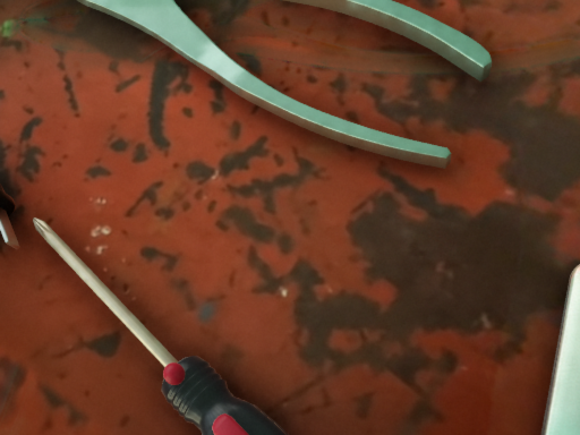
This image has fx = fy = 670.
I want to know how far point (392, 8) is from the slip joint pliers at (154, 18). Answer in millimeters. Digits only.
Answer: 83
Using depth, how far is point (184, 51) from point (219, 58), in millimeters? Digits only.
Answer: 14
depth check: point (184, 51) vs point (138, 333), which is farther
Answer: point (184, 51)
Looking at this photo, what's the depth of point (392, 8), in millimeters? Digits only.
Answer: 216
